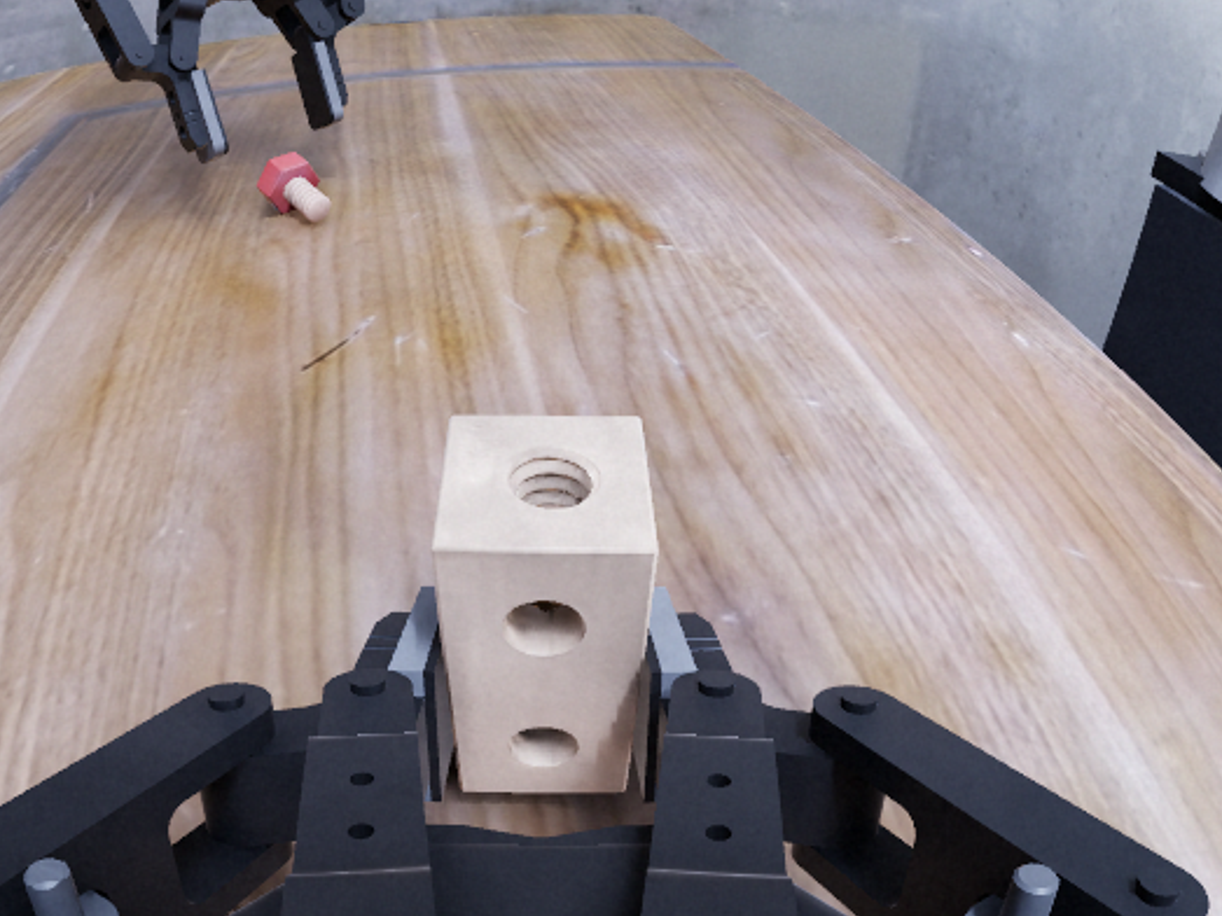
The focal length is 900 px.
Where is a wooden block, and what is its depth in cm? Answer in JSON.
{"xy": [526, 697], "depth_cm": 13.6}
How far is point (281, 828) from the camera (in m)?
0.110
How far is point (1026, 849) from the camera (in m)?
0.078
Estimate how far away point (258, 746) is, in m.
0.107
